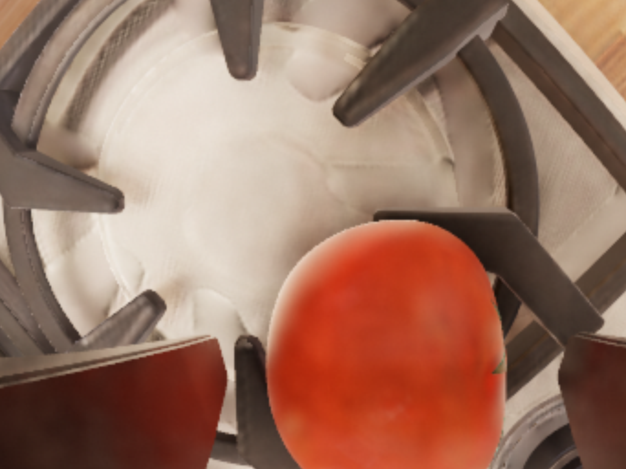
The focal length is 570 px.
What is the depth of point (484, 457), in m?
0.086
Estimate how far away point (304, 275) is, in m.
0.095
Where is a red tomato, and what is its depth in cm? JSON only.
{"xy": [418, 321], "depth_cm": 8.2}
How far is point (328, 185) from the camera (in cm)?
11.5
